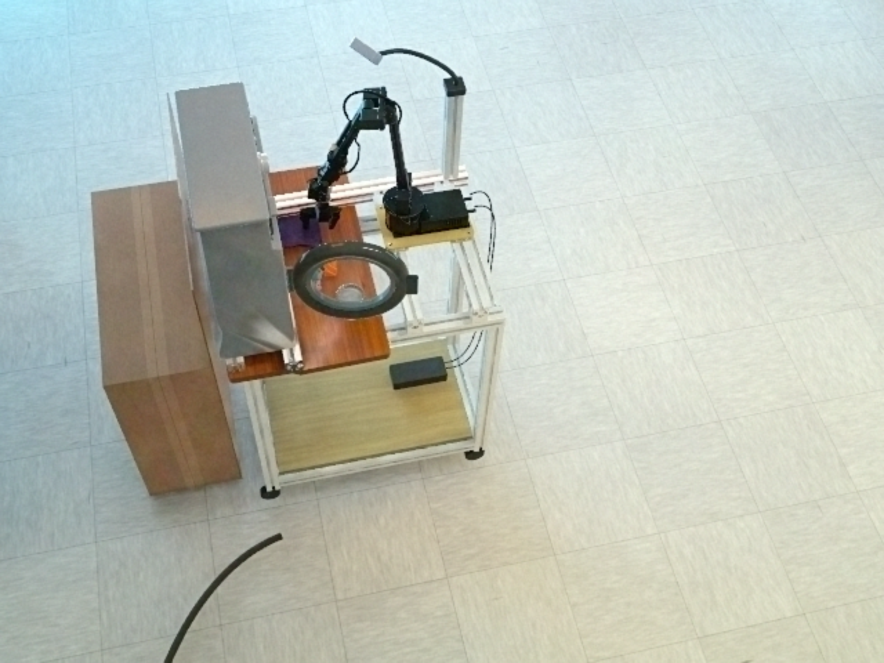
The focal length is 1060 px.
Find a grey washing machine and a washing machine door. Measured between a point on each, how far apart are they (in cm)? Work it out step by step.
Grey washing machine: at (228, 158), depth ≈ 207.8 cm
Washing machine door: at (373, 272), depth ≈ 223.1 cm
Gap in the image plane ≈ 34.8 cm
Depth gap = 223.1 - 207.8 = 15.3 cm
Distance = √(gap in the image plane² + depth gap²) = √(34.8² + 15.3²) = 38.0 cm
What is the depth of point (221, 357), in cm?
232.6
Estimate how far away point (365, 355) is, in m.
2.406
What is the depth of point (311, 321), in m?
2.455
